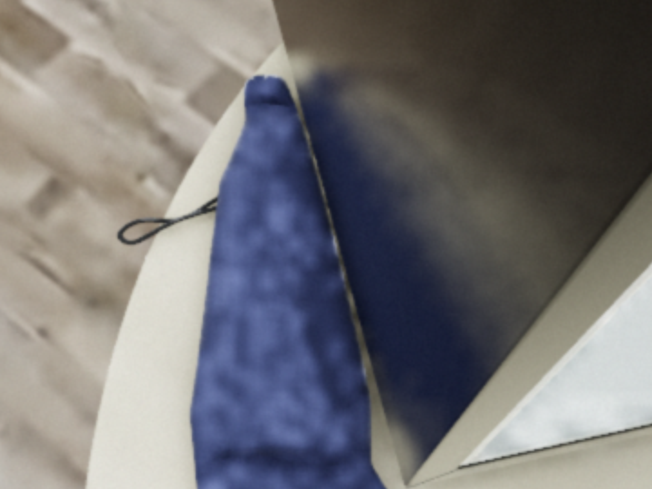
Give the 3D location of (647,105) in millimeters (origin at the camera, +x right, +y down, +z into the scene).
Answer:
(57, -24, 162)

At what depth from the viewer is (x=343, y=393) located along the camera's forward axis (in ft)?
1.407

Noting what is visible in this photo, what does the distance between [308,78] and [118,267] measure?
33.78 inches

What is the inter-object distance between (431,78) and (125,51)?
4.048 ft

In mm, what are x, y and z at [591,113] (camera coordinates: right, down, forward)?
(53, -26, 183)

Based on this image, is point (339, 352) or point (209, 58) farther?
point (209, 58)

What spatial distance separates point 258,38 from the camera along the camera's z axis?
146.3 cm

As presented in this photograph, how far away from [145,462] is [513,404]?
8.00 inches

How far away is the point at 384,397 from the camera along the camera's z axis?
42.1 cm

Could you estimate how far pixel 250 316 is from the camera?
0.439 metres

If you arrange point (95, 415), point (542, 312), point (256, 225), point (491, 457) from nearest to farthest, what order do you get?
point (542, 312), point (491, 457), point (256, 225), point (95, 415)

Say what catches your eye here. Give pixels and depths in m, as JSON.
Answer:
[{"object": "navy blue cloth", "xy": [258, 316], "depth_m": 0.438}]

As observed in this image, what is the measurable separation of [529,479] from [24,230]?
3.295 ft

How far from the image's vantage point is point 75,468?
1.140 metres

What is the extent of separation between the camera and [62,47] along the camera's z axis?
1426mm

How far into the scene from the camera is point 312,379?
422 millimetres

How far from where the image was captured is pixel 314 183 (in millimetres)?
480

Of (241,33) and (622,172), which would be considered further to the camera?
(241,33)
